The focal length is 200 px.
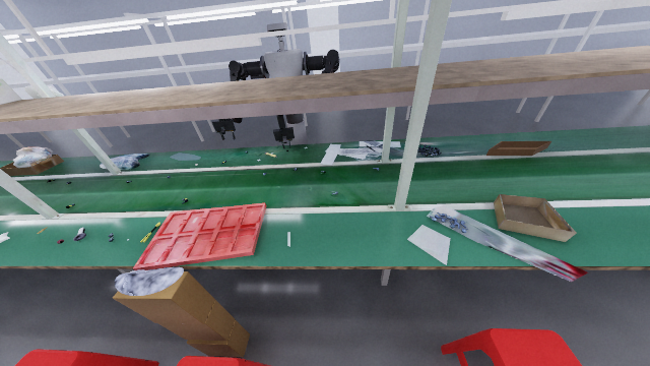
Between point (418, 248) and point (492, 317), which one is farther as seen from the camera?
point (492, 317)

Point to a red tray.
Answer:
[192, 229]

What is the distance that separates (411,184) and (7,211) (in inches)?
99.42

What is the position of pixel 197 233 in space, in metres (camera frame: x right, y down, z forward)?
(-0.607, 0.239, 0.941)

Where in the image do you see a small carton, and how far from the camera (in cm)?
(542, 216), 87.7 cm

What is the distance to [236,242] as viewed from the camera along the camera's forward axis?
897 millimetres

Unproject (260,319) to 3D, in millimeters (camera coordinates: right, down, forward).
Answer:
(-439, 929, 1345)

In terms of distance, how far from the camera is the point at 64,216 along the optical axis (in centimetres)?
116.4

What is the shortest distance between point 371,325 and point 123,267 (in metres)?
1.359

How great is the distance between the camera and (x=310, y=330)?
4.171 feet

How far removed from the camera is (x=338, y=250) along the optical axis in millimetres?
835

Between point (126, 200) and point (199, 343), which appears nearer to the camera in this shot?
point (199, 343)

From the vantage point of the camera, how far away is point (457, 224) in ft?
2.856

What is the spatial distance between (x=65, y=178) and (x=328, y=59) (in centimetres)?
224.6

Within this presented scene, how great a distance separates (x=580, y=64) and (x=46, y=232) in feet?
8.395

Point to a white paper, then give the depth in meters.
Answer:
(435, 241), 0.828 meters

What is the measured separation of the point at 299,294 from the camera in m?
1.454

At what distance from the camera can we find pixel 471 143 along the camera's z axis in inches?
55.96

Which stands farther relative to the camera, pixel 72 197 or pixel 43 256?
pixel 72 197

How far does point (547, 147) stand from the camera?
4.264 ft
